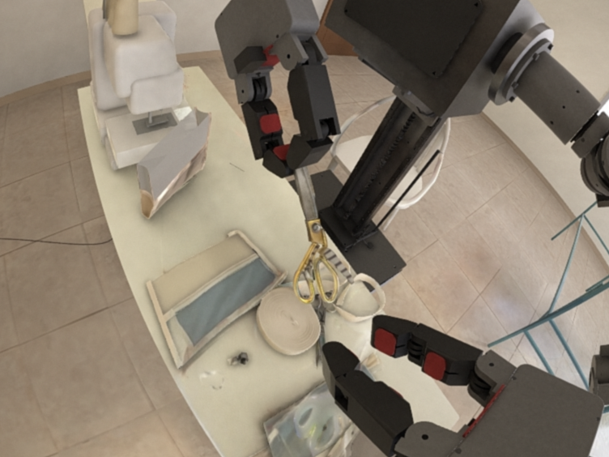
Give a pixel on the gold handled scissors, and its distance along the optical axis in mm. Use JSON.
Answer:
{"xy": [320, 236], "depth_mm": 455}

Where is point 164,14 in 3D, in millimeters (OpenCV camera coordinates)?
(-289, -445, 507)

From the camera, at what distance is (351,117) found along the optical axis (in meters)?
1.354

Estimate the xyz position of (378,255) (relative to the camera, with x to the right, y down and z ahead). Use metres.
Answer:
(0.273, 0.100, 1.139)

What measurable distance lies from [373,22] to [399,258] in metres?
0.881

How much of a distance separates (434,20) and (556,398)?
0.510 metres

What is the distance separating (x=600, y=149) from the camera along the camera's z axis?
293 mm

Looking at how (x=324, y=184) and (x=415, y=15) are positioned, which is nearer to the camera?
(x=415, y=15)

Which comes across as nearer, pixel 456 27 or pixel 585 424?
pixel 585 424

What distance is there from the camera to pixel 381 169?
0.946 meters

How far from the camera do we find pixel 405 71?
0.461 meters

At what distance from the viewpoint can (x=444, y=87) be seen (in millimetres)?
420

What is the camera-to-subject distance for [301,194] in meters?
0.433

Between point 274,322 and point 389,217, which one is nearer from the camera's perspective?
point 274,322

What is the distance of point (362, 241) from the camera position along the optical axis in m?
1.155

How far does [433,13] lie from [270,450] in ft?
2.291

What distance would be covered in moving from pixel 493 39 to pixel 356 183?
2.414 ft

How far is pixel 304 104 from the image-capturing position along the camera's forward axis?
346 millimetres
